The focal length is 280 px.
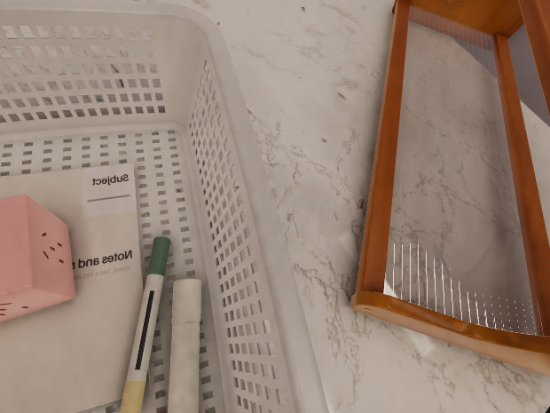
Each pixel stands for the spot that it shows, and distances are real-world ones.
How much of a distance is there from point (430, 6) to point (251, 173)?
48.3cm

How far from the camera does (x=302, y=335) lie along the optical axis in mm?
139

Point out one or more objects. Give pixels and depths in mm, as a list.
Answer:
- brown wooden rack (487, 271): 278 mm
- white plastic basket (182, 43): 222 mm

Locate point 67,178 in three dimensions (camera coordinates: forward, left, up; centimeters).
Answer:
(23.8, 18.3, 2.5)

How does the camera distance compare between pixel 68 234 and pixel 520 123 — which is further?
pixel 520 123

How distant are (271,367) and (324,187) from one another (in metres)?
0.192

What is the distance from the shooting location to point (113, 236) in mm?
229

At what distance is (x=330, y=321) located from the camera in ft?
0.823

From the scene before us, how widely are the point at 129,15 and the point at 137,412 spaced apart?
273 mm

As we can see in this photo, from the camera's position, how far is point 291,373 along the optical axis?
0.435ft

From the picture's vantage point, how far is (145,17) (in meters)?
0.202

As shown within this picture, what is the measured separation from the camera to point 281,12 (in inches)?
16.01

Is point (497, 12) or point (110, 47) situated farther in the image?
point (497, 12)

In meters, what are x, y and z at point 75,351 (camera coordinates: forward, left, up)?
(0.196, 0.140, -0.099)

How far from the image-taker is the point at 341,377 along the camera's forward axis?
23.6 cm

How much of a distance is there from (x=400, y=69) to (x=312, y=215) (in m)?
0.238

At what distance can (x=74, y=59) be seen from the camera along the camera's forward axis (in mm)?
212

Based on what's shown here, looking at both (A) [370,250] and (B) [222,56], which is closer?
(B) [222,56]
